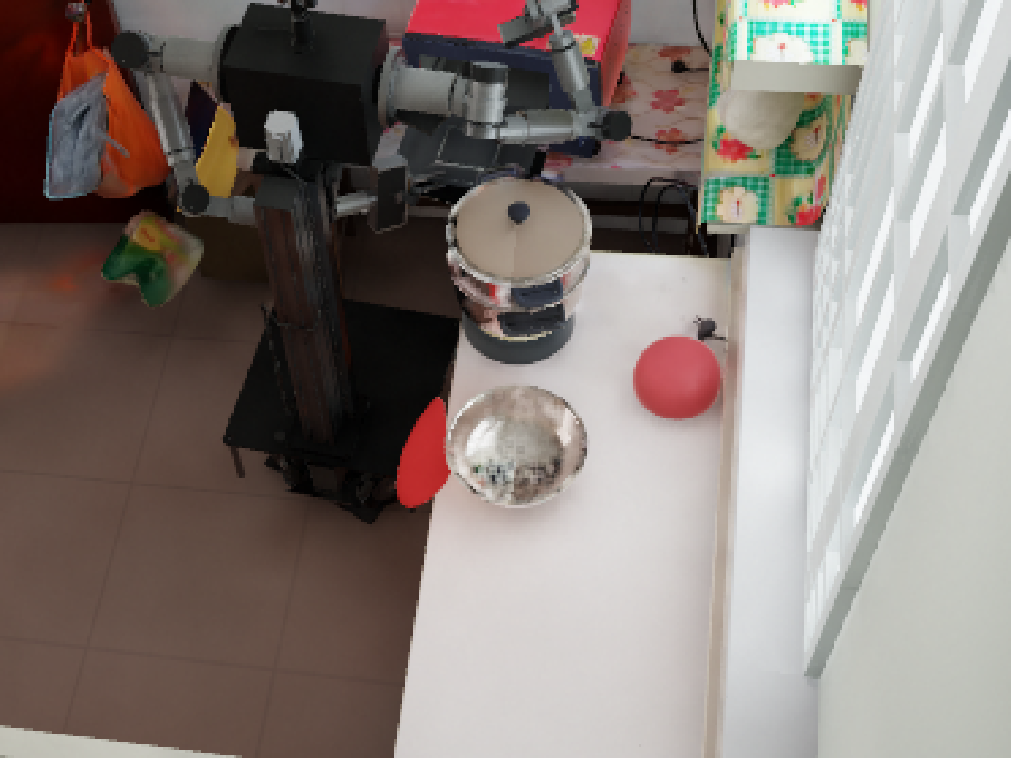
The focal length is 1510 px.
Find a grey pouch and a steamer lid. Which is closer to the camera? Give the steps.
Grey pouch: pixel (74, 110), depth ≈ 395.1 cm
Steamer lid: pixel (523, 210), depth ≈ 304.8 cm
Depths: 304.8 < 395.1
Closer: steamer lid
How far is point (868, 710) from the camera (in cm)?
217.0
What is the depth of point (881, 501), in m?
2.12
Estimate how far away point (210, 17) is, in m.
3.97
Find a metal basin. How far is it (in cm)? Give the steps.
Location: (531, 444)
Edges: (445, 446), (586, 446)
Apparent size = 586 - 445 = 141 px
True size ≈ 28.8 cm
Depth = focal length · true size / apparent size = 1510 · 28.8 / 141 = 308.4 cm
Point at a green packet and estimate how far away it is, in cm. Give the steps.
Location: (145, 240)
Edges: (137, 284), (175, 225)
Apparent size = √((175 - 137)² + (284 - 225)²) = 70 px
True size ≈ 19.5 cm
Depth = focal length · true size / apparent size = 1510 · 19.5 / 70 = 420.6 cm
